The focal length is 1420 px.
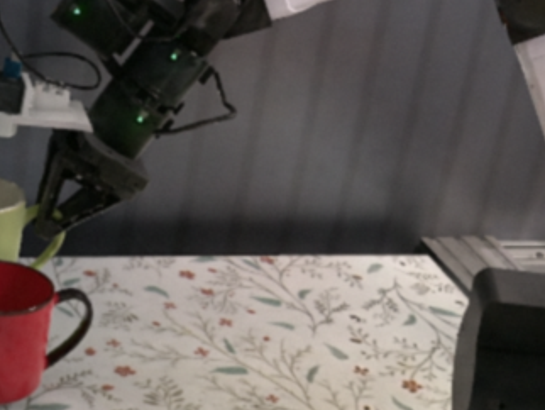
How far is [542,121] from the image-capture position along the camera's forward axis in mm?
1189

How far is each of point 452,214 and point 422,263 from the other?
0.305ft

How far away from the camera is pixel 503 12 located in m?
1.118

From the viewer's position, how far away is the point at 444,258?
4.961ft

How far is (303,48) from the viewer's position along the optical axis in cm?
139.5

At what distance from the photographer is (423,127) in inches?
58.28

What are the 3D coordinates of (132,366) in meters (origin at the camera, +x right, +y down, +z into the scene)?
(-0.117, 0.136, 1.200)

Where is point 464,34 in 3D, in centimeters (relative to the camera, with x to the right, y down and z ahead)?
(19.6, -17.3, 144.4)

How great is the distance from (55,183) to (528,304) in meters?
0.641

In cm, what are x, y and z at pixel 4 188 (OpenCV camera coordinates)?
(-22.9, -1.4, 122.7)

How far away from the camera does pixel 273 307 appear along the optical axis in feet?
4.393

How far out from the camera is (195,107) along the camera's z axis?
1.388m

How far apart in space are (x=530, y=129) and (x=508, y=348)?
93.9 centimetres

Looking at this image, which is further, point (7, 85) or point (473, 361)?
point (7, 85)

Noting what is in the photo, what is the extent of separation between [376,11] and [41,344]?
50.4cm

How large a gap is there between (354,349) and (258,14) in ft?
1.091

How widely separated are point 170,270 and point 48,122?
0.265 m

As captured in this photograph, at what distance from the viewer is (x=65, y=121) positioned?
3.807ft

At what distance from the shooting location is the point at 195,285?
4.445ft
